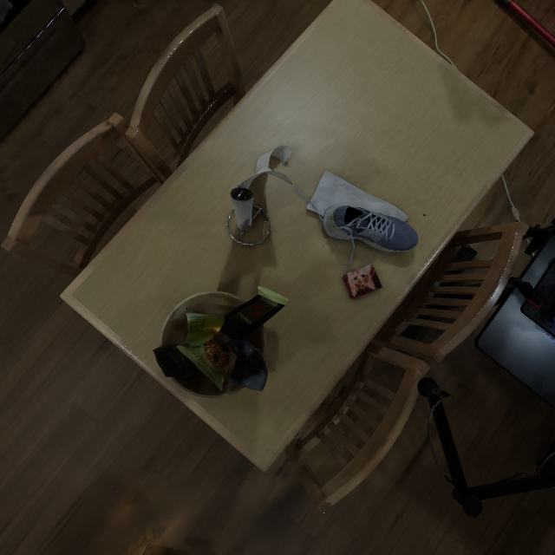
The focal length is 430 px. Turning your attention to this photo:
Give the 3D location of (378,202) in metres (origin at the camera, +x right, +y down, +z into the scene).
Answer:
(0.299, -0.222, 1.257)

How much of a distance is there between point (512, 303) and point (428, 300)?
11.61 inches

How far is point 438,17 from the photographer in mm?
2196

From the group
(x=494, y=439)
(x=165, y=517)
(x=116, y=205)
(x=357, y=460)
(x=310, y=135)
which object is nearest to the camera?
(x=357, y=460)

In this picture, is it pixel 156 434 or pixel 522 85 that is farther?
pixel 522 85

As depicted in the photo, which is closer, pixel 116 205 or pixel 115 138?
pixel 115 138

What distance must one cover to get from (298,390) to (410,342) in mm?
358

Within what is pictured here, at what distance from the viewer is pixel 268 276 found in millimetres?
1217

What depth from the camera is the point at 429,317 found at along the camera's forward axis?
2.009 m

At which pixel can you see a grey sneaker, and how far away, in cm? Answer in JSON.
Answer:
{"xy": [401, 236], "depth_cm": 117.8}

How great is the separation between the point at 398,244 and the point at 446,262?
380 mm

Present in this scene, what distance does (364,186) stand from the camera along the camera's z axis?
1.264 metres

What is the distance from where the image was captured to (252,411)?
117.1cm

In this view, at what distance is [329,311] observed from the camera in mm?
1215

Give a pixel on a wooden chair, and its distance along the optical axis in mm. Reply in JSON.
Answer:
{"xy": [49, 182], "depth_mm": 1114}

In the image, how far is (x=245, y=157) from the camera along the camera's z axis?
125.4cm

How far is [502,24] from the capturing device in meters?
2.212

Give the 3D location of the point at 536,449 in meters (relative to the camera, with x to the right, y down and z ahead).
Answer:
(1.197, 0.796, 1.966)

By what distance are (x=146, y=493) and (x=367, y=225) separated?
59.74 inches
